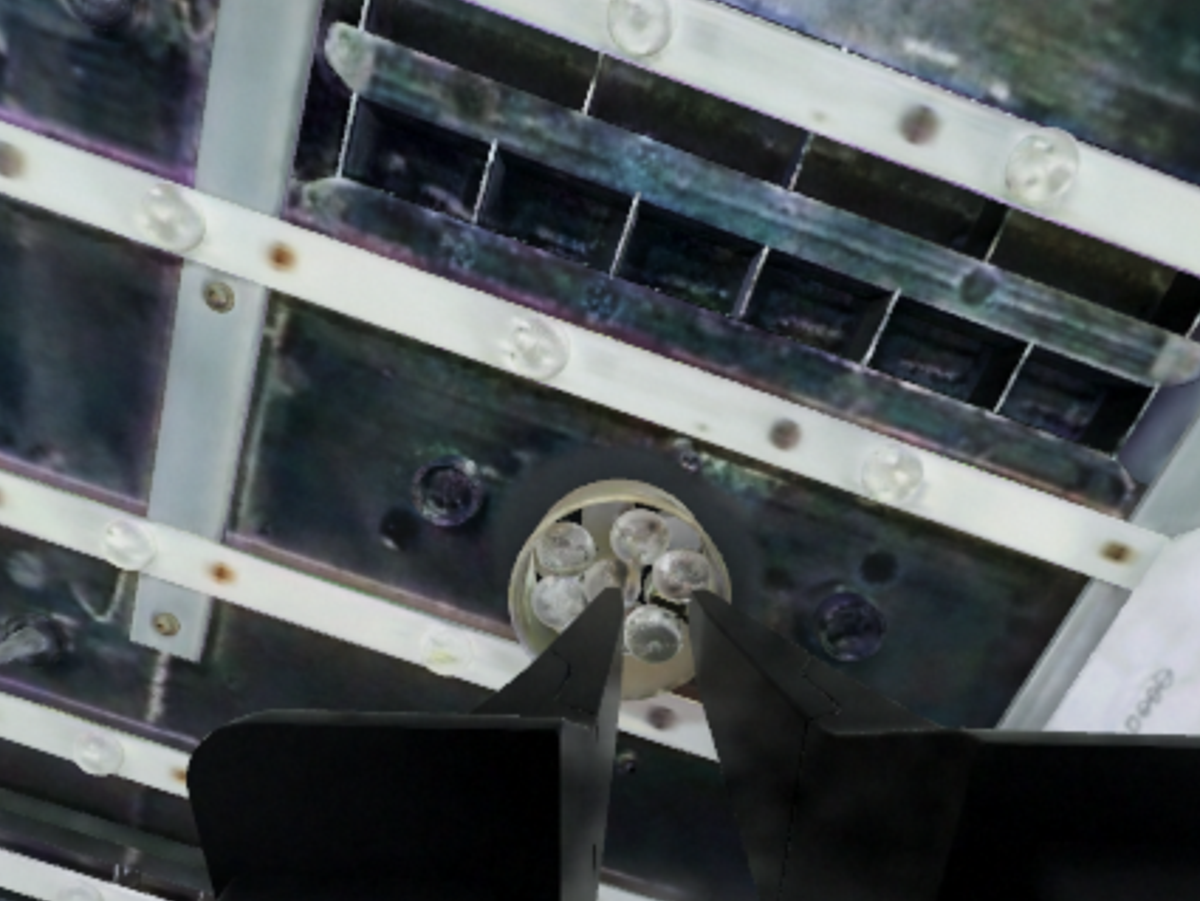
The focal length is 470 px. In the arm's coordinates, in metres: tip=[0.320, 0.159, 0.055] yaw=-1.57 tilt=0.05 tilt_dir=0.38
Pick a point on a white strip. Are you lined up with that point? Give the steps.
White strip: pixel (69, 896)
Spot straight below the gripper: (646, 560)
Gap right in the image ≈ -0.194 m
Gap up in the image ≈ -0.126 m
Image right, in the arm's axes = (cos(yaw), sin(yaw)) = (cos(-1.57), sin(-1.57)) = (0.001, -1.000)
Image up, in the arm's axes = (-sin(yaw), cos(yaw)) = (1.000, 0.001)
Move = gap right · image right + gap up · image up = -0.194 · (0.001, -1.000) + (-0.126) · (1.000, 0.001) = (-0.126, 0.194) m
Goal = tip + move = (0.320, 0.159) + (-0.126, 0.194) = (0.194, 0.353) m
Distance to move = √((-0.126)² + 0.194²) = 0.231 m
Lined up (within 0.02 m)? 0.231 ≥ 0.02, so no
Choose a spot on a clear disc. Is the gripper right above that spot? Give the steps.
Clear disc: pixel (653, 639)
Spot straight below the gripper: (646, 560)
Gap right in the image ≈ 0.001 m
Gap up in the image ≈ -0.014 m
Image right, in the arm's axes = (cos(yaw), sin(yaw)) = (cos(-1.57), sin(-1.57)) = (0.001, -1.000)
Image up, in the arm's axes = (-sin(yaw), cos(yaw)) = (1.000, 0.001)
Move = gap right · image right + gap up · image up = 0.001 · (0.001, -1.000) + (-0.014) · (1.000, 0.001) = (-0.014, -0.001) m
Goal = tip + move = (0.320, 0.159) + (-0.014, -0.001) = (0.306, 0.158) m
Distance to move = √((-0.014)² + (-0.001)²) = 0.014 m
Lined up (within 0.02 m)? 0.014 < 0.02, so yes
